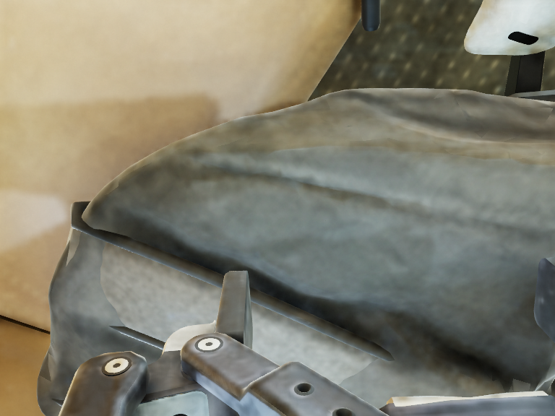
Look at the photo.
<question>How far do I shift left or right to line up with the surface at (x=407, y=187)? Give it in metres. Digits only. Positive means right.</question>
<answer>0.021</answer>
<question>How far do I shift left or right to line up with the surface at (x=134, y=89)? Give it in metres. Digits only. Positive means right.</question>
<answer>-0.112</answer>
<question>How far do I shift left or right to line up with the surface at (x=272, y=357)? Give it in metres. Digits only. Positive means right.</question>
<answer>-0.036</answer>
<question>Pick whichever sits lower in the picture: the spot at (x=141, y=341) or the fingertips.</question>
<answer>the spot at (x=141, y=341)</answer>
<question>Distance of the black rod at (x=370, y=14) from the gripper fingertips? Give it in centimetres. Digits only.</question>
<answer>17.5</answer>
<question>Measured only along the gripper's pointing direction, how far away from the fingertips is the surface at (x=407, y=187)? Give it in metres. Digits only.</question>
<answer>0.057</answer>
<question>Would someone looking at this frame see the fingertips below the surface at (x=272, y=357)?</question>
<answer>no</answer>
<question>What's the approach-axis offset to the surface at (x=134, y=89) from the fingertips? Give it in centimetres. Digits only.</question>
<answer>14.4</answer>
